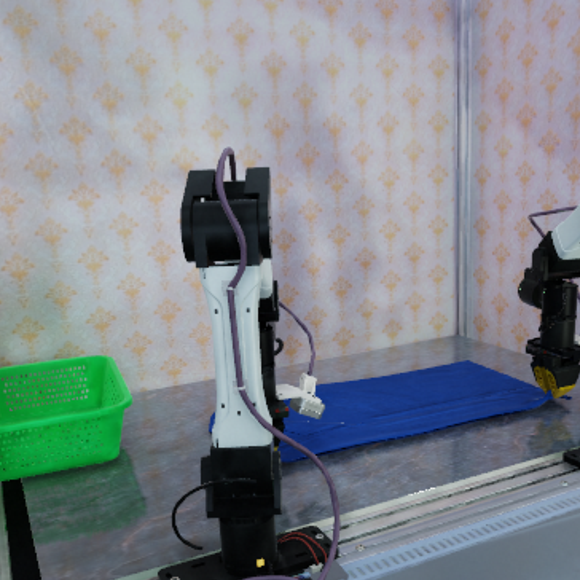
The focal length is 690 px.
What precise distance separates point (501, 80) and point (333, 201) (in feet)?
1.54

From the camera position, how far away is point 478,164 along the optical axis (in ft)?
5.66

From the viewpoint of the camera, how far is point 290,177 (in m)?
1.58

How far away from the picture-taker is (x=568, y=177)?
1.48 m

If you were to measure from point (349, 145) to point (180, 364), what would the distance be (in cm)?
63.5

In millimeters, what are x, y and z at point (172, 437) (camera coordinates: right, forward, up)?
(-204, 1181, -259)

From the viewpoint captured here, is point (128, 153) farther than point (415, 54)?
No

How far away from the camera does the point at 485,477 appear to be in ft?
3.17

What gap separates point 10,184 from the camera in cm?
134.4

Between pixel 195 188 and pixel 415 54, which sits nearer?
pixel 195 188

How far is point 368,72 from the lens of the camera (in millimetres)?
1633

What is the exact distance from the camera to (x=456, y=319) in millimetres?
1812

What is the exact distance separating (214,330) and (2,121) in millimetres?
835

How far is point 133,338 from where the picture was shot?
1.47 m

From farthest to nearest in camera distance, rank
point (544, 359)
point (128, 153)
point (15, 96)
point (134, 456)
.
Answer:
1. point (128, 153)
2. point (15, 96)
3. point (544, 359)
4. point (134, 456)

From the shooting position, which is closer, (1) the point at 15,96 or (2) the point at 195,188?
(2) the point at 195,188

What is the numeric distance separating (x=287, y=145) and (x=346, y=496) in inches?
35.04

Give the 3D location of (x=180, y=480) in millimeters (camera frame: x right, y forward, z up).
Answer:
(-163, 1003, -285)

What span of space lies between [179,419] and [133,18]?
0.78 m

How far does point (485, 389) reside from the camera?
1.32 m

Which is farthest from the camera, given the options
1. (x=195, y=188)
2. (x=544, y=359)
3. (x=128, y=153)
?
(x=128, y=153)

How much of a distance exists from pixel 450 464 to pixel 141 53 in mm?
987

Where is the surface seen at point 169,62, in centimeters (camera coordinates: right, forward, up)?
(-24.0, 144.4, 44.7)
